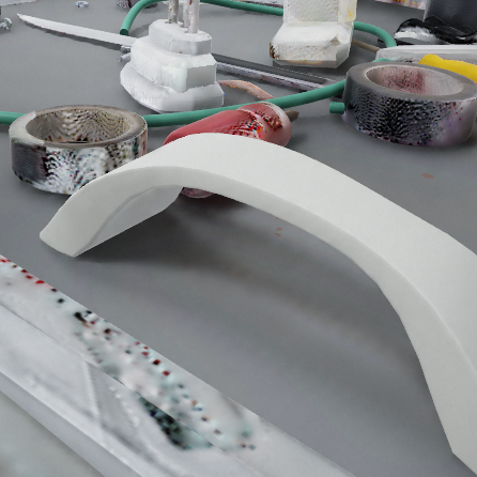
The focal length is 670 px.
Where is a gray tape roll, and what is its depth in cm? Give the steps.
Location: (445, 121)
Edge pixels: (344, 90), (475, 117)
Size in pixels = √((475 - 344)² + (117 - 90)²) = 134 px
True size ≈ 5.5 cm
Depth = focal length · true size / size in pixels = 670 · 5.5 / 134 = 27.5 cm
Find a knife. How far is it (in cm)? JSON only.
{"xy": [235, 65], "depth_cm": 35.2}
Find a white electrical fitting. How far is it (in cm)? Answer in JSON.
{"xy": [152, 71], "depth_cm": 29.8}
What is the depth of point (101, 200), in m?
0.183
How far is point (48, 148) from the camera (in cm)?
22.0
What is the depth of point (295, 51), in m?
0.364
